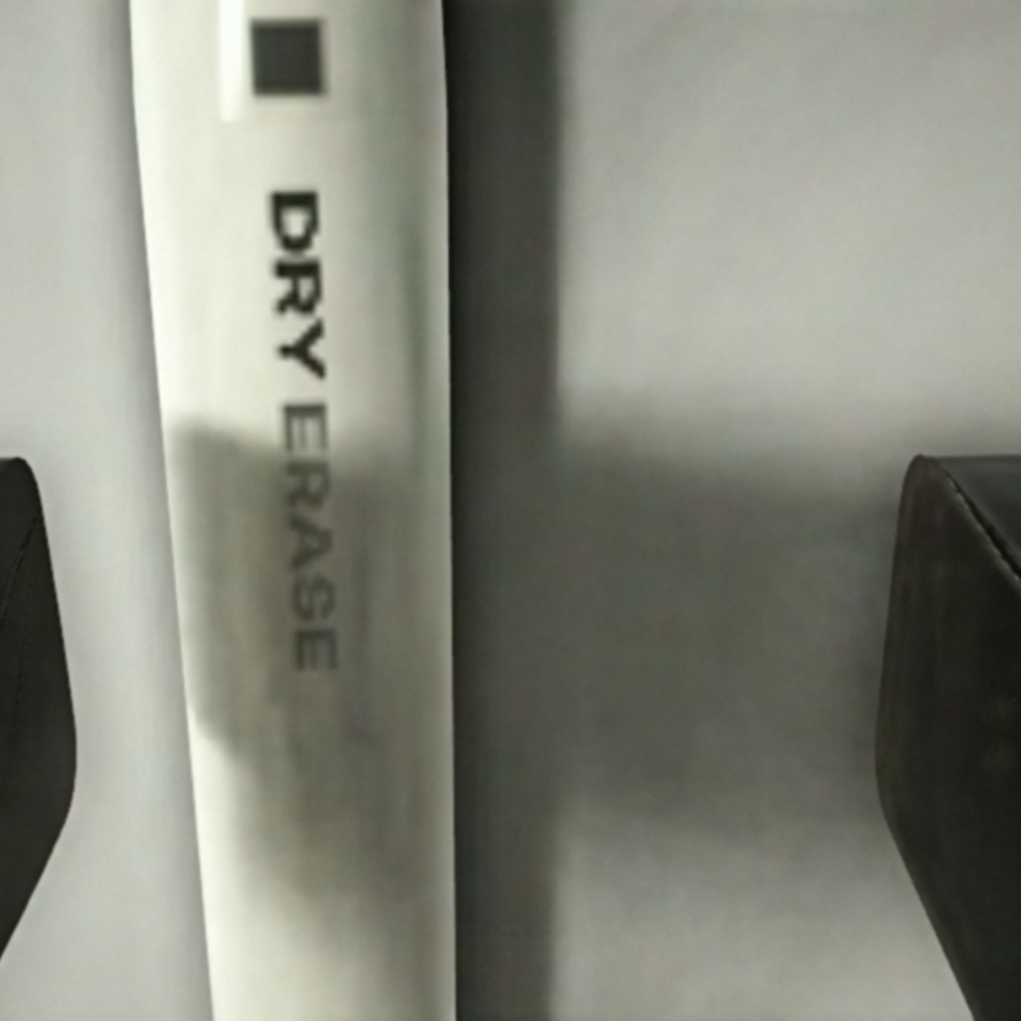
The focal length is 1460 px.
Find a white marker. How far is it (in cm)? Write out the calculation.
Pixel: (302, 663)
Edges: (170, 512), (450, 507)
Apparent size = √((450 − 170)² + (512 − 507)²) = 280 px
Actual size ≈ 1.8 cm
Distance = focal length × actual size / apparent size = 1460 × 1.8 / 280 = 9.4 cm
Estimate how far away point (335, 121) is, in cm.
8.0
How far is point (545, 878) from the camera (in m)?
0.119
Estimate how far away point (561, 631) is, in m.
0.111
